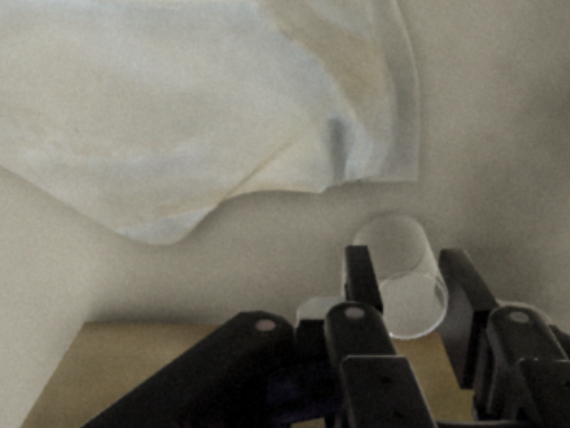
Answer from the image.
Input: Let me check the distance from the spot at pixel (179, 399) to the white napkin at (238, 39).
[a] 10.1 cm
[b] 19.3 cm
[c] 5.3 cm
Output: [a]
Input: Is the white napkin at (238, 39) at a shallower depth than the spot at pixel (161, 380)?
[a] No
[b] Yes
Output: [a]
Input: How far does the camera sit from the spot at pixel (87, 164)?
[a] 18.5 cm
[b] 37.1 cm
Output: [a]
